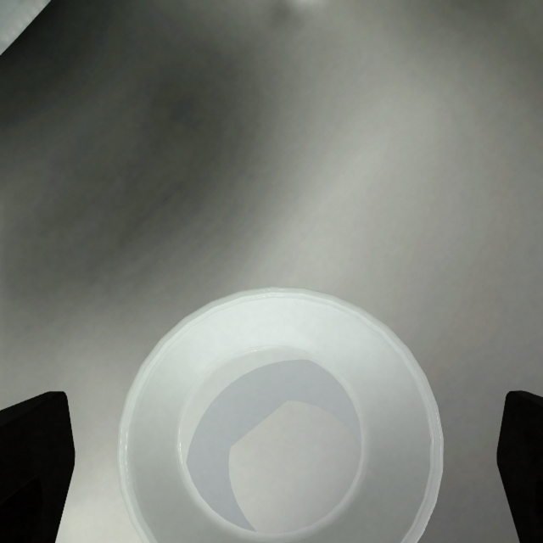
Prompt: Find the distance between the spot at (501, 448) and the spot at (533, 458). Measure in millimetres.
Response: 13 millimetres

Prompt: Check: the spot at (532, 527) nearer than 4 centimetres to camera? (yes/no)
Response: no

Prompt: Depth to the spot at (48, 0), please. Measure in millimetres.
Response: 90 millimetres

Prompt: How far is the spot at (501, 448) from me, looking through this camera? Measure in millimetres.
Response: 104 millimetres

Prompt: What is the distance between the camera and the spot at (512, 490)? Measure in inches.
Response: 3.9 inches

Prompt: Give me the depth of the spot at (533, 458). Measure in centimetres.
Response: 9.1 centimetres

